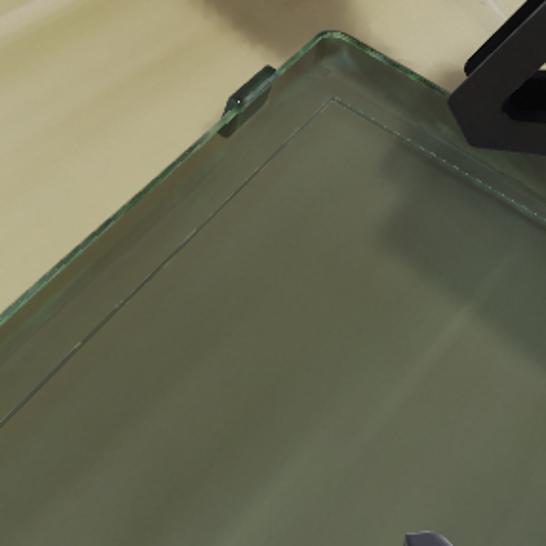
| 3D dist the surface at 520,147 to the surface at 526,10 | 3 cm |
| measured depth of the surface at 526,10 | 31 cm |
| viewer distance to the surface at 520,147 | 31 cm |
| the surface at 497,84 camera range | 30 cm |
| distance from camera to the surface at 491,78 | 31 cm |
| measured depth of the surface at 493,78 | 30 cm |
| the surface at 516,145 camera range | 31 cm |
| range to the surface at 520,39 | 29 cm |
